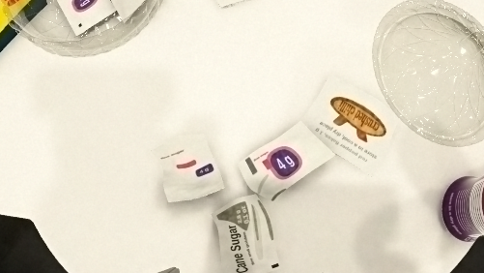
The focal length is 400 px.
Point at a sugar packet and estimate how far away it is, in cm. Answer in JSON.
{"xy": [298, 150], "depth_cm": 25.4}
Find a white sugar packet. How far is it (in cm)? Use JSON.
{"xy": [254, 257], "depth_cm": 24.2}
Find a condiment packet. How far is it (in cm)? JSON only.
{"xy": [355, 135], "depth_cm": 26.8}
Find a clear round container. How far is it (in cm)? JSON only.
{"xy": [428, 81], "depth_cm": 25.7}
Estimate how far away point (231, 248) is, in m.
0.243
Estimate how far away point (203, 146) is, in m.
0.263
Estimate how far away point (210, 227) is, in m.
0.252
